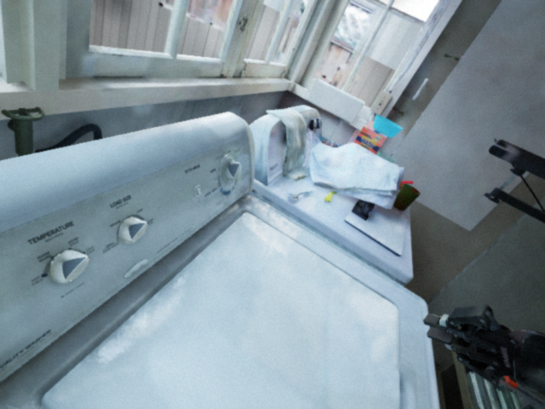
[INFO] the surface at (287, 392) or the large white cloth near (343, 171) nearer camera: surface at (287, 392)
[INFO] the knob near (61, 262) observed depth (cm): 32.9
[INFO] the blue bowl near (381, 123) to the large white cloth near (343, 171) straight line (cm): 27.4
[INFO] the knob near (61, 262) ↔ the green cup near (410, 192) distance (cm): 113.1
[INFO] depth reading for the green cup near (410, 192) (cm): 113.3
